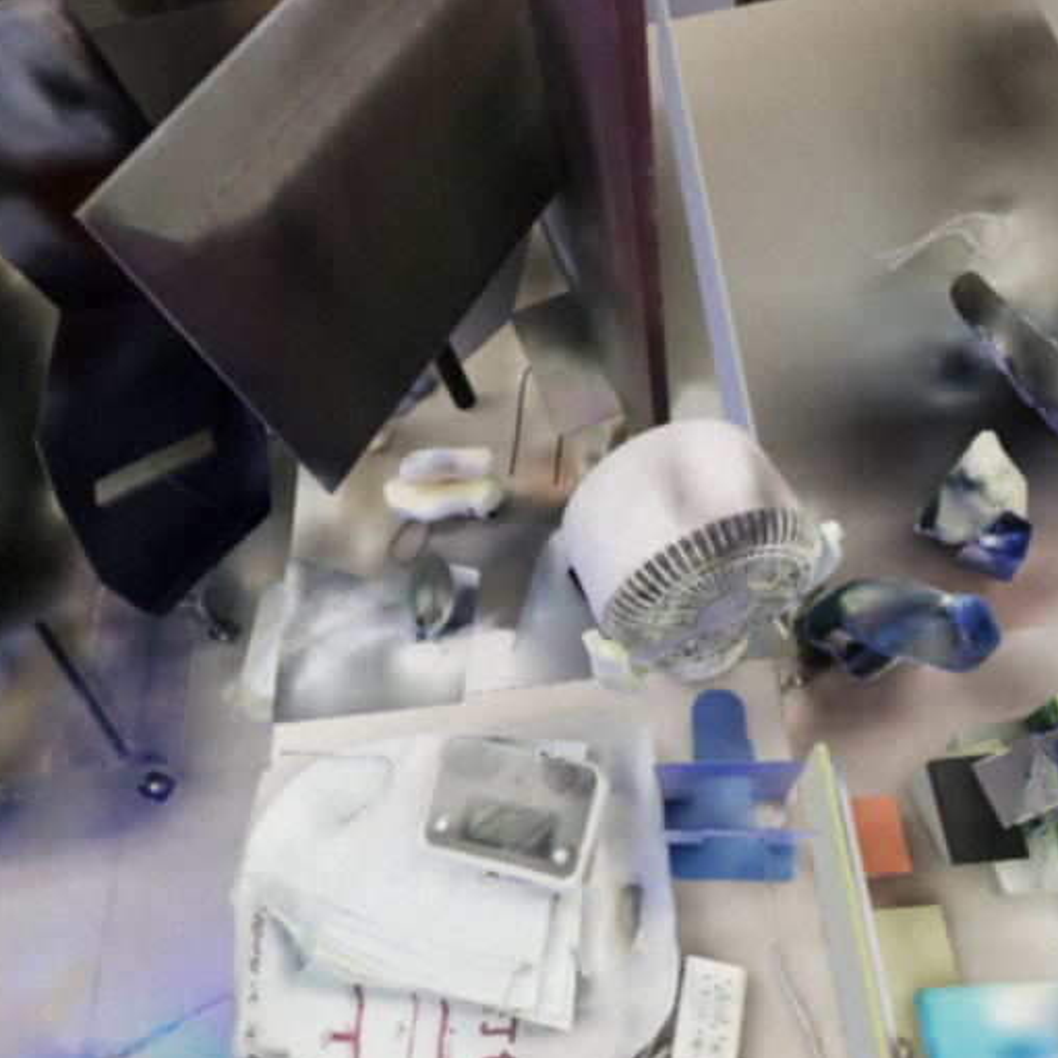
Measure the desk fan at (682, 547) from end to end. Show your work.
Real size ≈ 22.2 cm
Opposite edges: (581, 639), (772, 466)
Size in pixels = √((772 − 581)² + (639 − 466)²) = 258 px
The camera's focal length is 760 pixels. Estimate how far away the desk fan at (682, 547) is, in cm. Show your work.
Distance from the camera = focal length × real size ÷ size in pixels = 760 × 22.2 ÷ 258 = 65.4 cm
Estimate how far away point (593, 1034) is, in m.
0.705
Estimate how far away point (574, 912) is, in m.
0.729
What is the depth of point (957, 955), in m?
0.714
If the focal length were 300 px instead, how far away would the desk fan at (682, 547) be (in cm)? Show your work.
Distance from the camera = focal length × real size ÷ size in pixels = 300 × 22.2 ÷ 258 = 25.8 cm
